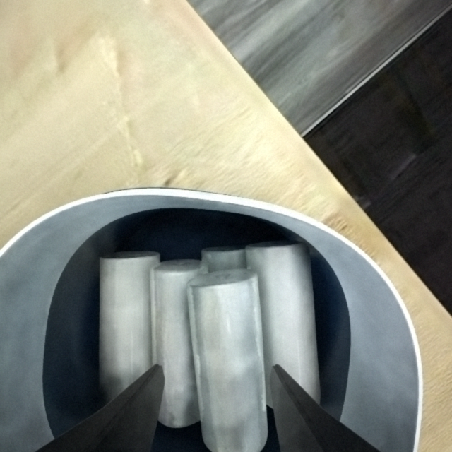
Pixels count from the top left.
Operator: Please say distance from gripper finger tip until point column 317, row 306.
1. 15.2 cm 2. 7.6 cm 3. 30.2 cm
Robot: 2. 7.6 cm
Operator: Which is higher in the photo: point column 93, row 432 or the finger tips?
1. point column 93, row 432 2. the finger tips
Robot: 2. the finger tips
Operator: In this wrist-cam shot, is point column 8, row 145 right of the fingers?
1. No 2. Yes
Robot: 1. No
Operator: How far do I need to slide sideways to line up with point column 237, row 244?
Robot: Right: 1.1 cm
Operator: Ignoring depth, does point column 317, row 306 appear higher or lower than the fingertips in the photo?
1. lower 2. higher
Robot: 2. higher
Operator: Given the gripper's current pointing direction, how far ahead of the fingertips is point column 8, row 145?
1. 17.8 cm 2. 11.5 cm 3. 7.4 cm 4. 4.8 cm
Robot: 2. 11.5 cm
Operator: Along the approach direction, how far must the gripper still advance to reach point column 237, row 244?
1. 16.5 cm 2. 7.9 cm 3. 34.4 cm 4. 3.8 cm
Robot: 2. 7.9 cm
